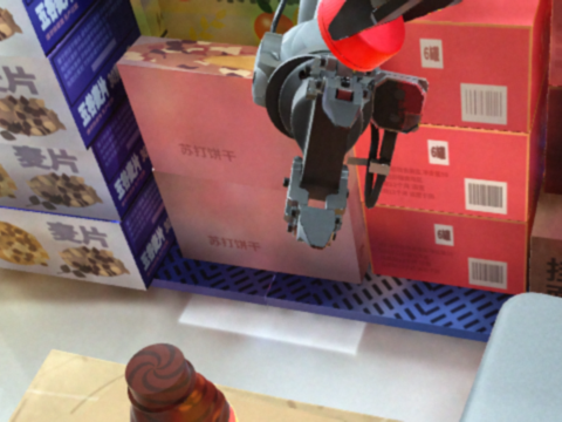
Of the point at (466, 170) and the point at (377, 283), the lower depth value goes to the point at (466, 170).
Between the point at (203, 386) and the point at (546, 245), the one that lies farther from the camera is the point at (546, 245).
How much farther the point at (248, 67) is than the point at (169, 363) from the camera: 111 centimeters.
In this image, the depth of the point at (218, 179) is roughly 180 centimeters.
The direct distance between the point at (377, 283) and the point at (248, 67) works out to 57 centimeters.
